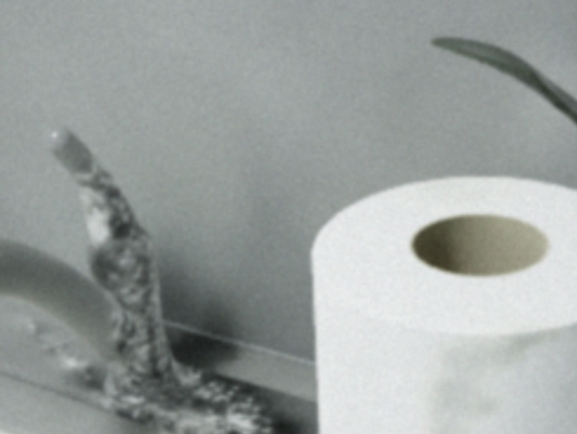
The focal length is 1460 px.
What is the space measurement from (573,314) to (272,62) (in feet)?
1.489

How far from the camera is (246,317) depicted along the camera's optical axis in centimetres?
90.9

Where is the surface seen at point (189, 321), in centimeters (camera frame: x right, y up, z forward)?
(-6.4, -6.7, 93.7)

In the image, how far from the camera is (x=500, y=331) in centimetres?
38.1

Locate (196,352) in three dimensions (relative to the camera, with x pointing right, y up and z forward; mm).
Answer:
(-58, -85, 914)

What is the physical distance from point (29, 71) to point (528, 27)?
0.342 metres

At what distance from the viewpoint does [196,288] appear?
3.022ft

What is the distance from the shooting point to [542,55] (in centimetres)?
72.9

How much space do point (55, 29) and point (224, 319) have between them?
0.209m

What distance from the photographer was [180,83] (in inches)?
33.79

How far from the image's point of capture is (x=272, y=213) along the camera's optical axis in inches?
33.96

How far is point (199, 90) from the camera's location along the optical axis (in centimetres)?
85.3

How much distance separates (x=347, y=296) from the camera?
400mm

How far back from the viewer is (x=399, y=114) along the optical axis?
78.7 centimetres

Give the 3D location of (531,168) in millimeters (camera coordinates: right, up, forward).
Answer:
(125, 25, 759)

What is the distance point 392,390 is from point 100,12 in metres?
0.518
